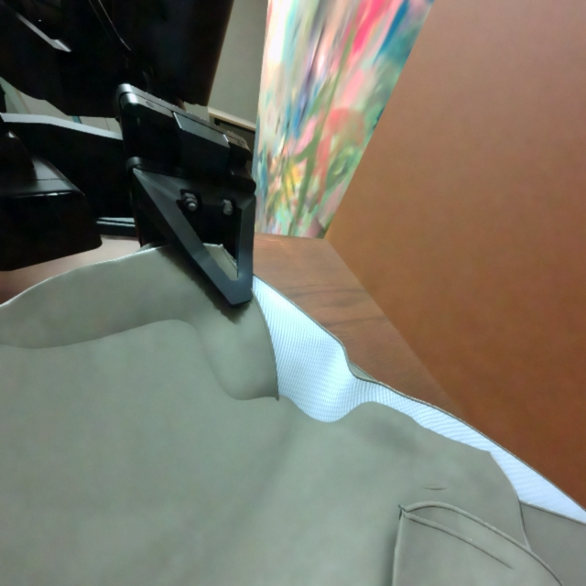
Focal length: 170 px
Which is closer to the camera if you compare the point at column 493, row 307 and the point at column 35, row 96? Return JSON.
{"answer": "point at column 35, row 96"}
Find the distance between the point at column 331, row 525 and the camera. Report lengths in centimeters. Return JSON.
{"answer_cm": 7.3}
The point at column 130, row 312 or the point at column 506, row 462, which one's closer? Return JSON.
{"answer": "point at column 130, row 312"}
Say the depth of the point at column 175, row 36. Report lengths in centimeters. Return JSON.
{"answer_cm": 10.2}
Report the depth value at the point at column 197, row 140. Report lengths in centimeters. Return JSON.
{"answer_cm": 8.9}
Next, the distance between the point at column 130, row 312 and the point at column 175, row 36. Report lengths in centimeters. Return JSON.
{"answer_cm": 16.2}
